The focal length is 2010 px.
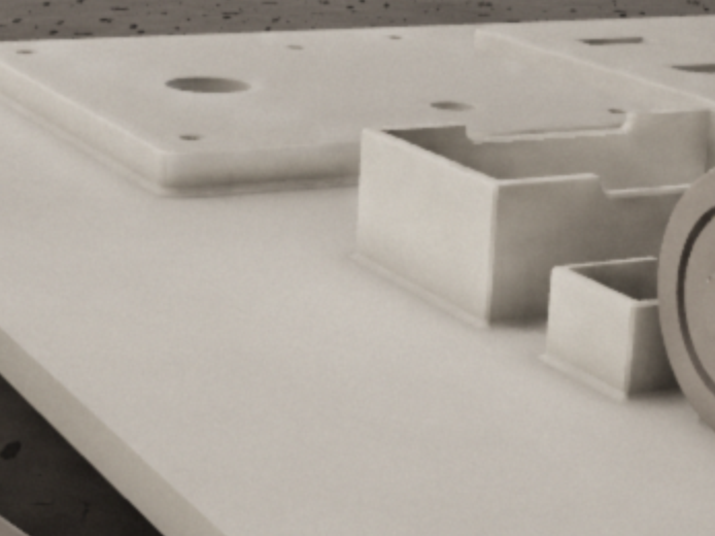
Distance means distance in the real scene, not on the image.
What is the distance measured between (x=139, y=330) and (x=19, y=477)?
0.126 feet

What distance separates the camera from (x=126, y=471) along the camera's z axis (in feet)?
0.746

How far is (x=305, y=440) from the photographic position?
0.757 feet

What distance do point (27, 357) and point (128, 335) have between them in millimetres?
15

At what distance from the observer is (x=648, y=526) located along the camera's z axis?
0.211 meters

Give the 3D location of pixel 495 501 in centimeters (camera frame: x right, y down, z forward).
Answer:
(1.5, 2.5, 21.6)

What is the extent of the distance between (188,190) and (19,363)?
0.087 m

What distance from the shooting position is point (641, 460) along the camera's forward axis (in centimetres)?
23.0

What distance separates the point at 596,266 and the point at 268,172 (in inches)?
3.87

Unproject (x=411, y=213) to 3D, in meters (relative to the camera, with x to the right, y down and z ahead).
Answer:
(0.008, -0.008, 0.292)

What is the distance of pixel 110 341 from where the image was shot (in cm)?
26.2

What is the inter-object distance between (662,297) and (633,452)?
2.3cm

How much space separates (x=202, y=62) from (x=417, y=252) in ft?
0.474

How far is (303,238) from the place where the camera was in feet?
1.042

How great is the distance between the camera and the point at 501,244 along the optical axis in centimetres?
27.3

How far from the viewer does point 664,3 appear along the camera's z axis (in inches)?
25.92

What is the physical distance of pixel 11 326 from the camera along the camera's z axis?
26.6cm

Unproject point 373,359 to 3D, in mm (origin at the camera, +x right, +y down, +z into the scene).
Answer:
(2, 12, 260)
